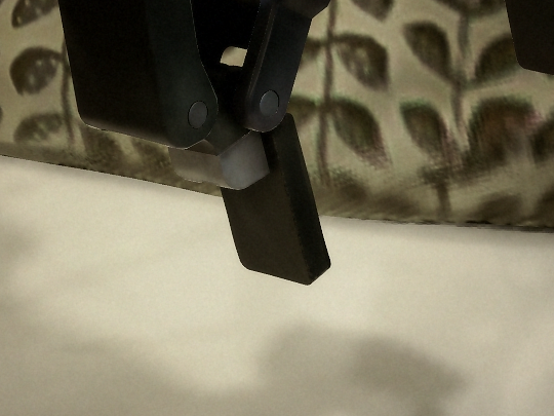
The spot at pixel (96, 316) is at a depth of 71.4 cm.
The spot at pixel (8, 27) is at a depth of 76.6 cm.
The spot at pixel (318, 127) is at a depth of 73.0 cm.
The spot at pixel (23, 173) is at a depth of 77.9 cm.
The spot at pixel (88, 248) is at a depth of 74.2 cm.
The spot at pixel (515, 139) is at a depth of 71.9 cm.
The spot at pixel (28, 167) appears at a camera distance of 78.1 cm.
